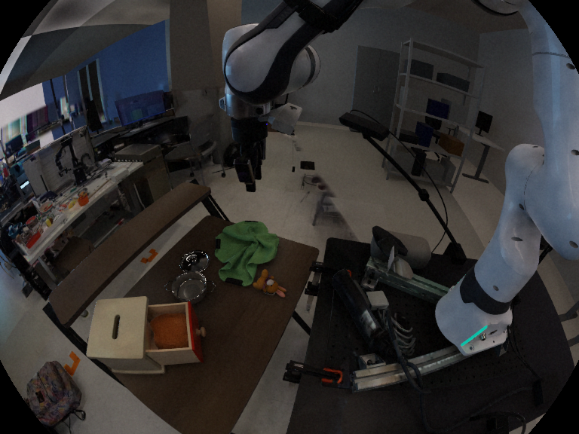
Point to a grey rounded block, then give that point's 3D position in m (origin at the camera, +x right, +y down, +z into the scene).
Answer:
(402, 256), at (0.309, 0.109, 0.550)

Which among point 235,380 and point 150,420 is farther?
point 150,420

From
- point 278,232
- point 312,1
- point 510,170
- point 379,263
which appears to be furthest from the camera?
point 278,232

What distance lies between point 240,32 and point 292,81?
145mm

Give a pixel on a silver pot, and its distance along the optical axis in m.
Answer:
[190, 282], 0.565 m

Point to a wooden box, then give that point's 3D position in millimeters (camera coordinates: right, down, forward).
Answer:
(130, 345), at (-304, 246, 299)

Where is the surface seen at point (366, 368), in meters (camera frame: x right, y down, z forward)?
(0.140, 0.274, 0.322)

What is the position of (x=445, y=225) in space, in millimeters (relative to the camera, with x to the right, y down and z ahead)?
(521, 29, 618)

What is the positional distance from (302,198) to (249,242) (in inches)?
62.22

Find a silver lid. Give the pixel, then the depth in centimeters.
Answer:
[192, 258], 62.2 centimeters

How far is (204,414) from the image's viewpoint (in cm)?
29.5

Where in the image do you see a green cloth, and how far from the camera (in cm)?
[258,246], 67.1 cm

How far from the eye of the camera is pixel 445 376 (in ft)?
1.009

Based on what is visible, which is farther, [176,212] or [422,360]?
[176,212]

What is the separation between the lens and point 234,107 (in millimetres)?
364

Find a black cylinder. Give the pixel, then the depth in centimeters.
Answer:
(375, 342), 35.9 centimeters

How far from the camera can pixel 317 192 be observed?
2.338 meters

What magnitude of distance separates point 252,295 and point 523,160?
2.127 ft

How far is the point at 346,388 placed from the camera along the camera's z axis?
1.073 feet

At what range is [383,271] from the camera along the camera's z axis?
1.684 feet

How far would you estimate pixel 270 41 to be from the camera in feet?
0.655

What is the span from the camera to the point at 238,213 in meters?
2.009

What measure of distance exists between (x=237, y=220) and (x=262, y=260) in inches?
53.62
